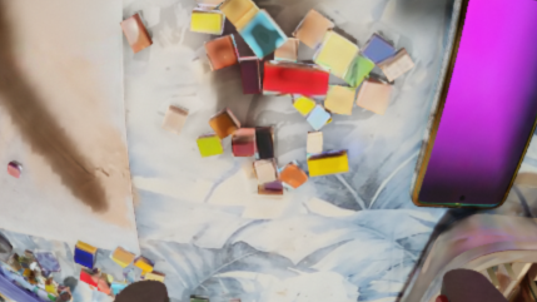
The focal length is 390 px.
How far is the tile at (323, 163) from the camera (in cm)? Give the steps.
Physical size ≈ 2.7 cm
Edge pixels: (308, 165), (347, 161)
Size in pixels = √((347 − 308)² + (165 − 161)²) = 39 px
Distance = focal length × physical size ÷ size in pixels = 390 × 2.7 ÷ 39 = 27.0 cm
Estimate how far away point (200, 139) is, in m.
0.247
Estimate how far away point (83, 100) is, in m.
0.230
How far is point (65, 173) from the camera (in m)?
0.264
